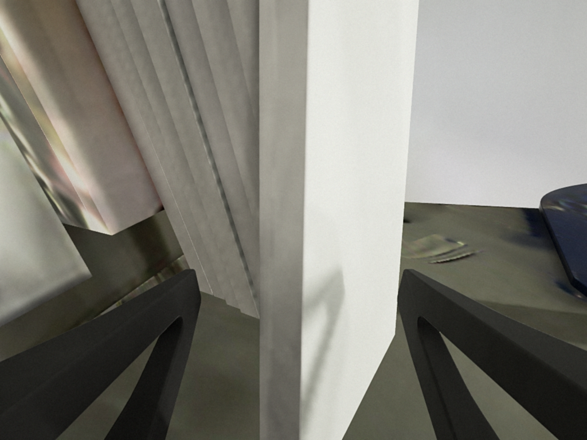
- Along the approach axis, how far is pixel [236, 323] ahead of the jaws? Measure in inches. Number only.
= 8.7
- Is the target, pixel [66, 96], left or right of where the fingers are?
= left
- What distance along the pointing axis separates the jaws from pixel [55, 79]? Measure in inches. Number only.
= 2.8
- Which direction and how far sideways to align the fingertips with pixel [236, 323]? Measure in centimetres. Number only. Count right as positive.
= -9.0
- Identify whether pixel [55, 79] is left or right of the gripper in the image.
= left
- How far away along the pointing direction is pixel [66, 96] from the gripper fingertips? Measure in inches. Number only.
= 2.8
